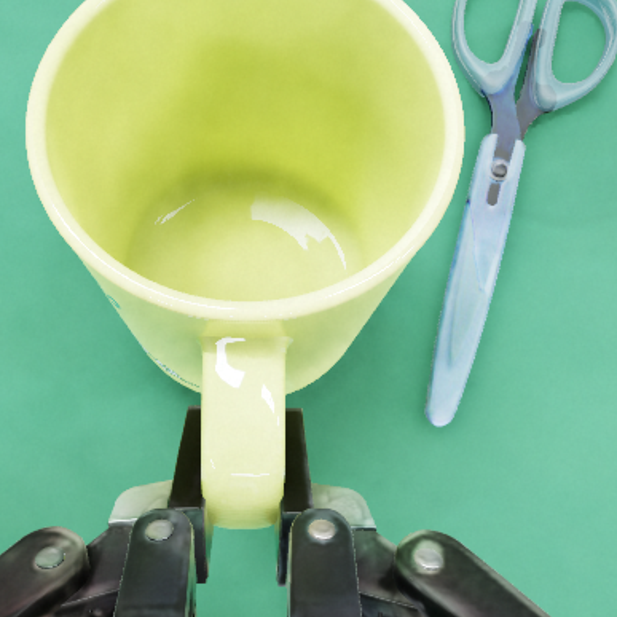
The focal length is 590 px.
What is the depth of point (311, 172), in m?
0.199
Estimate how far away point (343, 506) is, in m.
0.121
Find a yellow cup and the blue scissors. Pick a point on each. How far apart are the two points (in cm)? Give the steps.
Yellow cup: at (343, 158), depth ≈ 18.0 cm
Blue scissors: at (498, 80), depth ≈ 22.5 cm
Gap across the image ≈ 7.8 cm
Depth gap = 22.5 − 18.0 = 4.5 cm
Distance = √(gap across the image² + depth gap²) = √(7.8² + 4.5²) = 9.0 cm
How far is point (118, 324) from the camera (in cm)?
21.3
